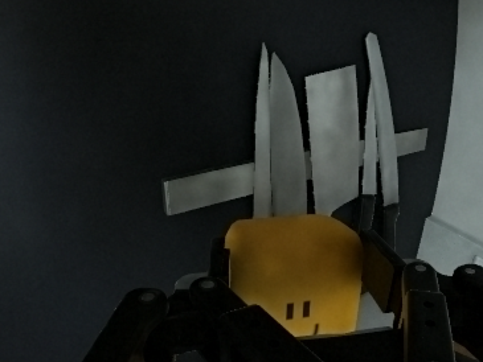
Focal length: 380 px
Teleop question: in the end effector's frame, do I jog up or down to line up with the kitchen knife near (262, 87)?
up

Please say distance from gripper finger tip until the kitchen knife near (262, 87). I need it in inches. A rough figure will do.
8

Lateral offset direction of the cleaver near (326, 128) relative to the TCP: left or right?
right

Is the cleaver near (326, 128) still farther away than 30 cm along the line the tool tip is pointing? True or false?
False

